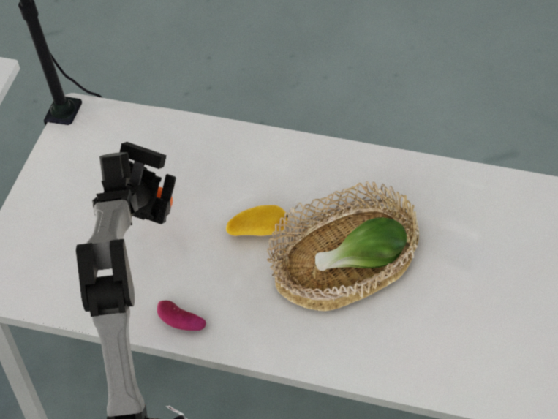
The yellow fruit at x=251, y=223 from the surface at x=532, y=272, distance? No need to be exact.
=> Close to 2 feet.
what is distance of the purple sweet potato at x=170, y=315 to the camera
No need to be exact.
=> Around 14 feet.
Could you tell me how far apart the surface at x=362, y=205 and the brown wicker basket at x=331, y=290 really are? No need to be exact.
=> About 1 foot, straight-line.
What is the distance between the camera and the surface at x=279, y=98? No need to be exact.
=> 19 feet from the camera.
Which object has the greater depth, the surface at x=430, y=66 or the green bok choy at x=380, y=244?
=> The surface at x=430, y=66 sits farther back.
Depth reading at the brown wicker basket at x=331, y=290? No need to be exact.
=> Estimated at 14 feet.
